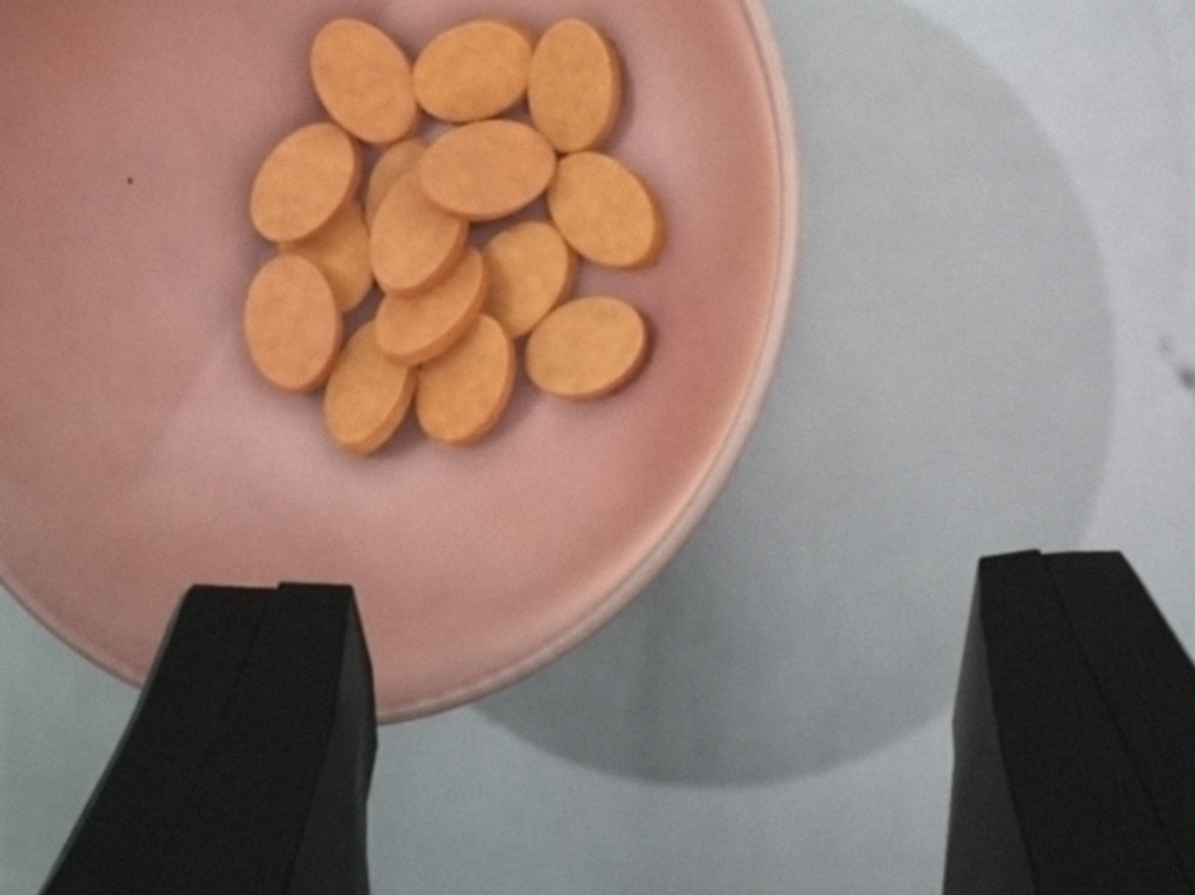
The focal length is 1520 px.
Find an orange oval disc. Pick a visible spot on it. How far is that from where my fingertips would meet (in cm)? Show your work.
Where the fingertips would meet: pixel (665, 654), depth ≈ 12.2 cm
Orange oval disc: pixel (454, 170), depth ≈ 23.9 cm
Forward = object depth - fingertip depth = 23.9 - 12.2 = 11.7 cm
Right of the fingertips ≈ -3.5 cm
Down from the fingertips ≈ -4.3 cm
Distance = sqrt(forward^2 + right^2 + down^2) = sqrt(11.7^2 + (-3.5)^2 + (-4.3)^2) = 12.9 cm
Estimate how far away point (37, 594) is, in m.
0.203
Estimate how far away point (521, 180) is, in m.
0.241
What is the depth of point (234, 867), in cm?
9.0
